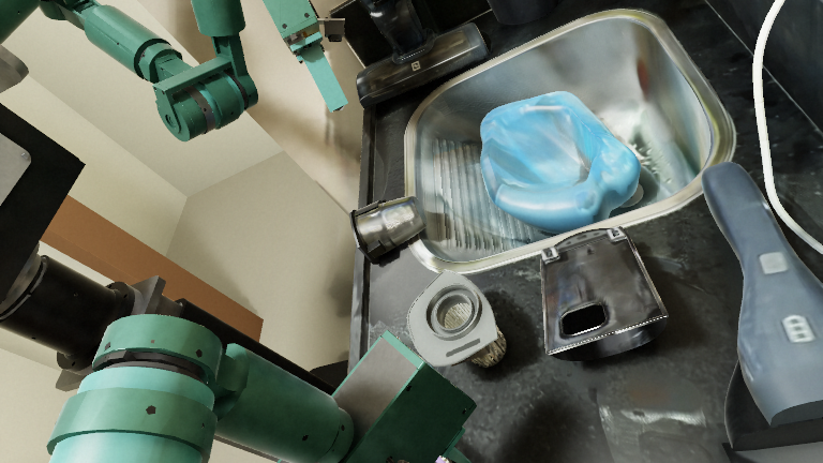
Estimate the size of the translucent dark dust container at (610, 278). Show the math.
True size ≈ 13.0 cm
Opposite edges: (581, 231), (612, 354)
Size in the image = √((612 − 581)² + (354 − 231)²) = 127 px
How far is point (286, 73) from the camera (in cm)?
111.9
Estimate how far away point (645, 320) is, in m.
0.40
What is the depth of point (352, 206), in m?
1.46
